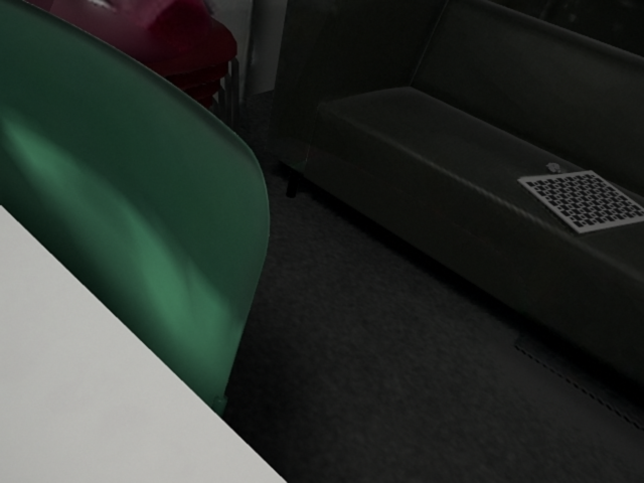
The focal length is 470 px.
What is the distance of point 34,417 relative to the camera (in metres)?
0.178

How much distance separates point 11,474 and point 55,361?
4.6 centimetres

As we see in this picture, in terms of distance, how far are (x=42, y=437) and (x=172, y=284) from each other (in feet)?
0.681

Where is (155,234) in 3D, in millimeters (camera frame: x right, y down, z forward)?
(-137, -5, 388)

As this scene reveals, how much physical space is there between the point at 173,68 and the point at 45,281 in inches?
31.75

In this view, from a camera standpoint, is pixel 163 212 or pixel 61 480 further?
pixel 163 212

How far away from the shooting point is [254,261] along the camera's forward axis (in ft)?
0.962

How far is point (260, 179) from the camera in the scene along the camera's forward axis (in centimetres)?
28.6

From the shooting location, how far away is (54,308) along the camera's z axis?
217 millimetres

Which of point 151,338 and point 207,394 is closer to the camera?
point 207,394

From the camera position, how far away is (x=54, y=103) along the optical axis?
432 mm

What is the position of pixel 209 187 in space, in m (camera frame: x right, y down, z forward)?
(-0.077, -0.037, 0.326)

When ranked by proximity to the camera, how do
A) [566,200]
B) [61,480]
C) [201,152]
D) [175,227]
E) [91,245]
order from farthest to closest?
1. [566,200]
2. [91,245]
3. [175,227]
4. [201,152]
5. [61,480]

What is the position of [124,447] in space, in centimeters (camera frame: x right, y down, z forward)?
(-7.4, 7.7, 17.7)

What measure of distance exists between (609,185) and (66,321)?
4.409 ft

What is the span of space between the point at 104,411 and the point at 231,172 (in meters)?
0.165

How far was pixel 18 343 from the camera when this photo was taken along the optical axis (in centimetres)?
20.0

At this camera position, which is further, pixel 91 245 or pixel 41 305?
pixel 91 245

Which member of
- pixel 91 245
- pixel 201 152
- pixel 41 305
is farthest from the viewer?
pixel 91 245

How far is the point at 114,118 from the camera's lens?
397mm

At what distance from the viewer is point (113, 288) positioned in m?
0.449

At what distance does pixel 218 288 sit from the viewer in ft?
1.070

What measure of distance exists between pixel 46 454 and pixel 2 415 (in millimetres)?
25
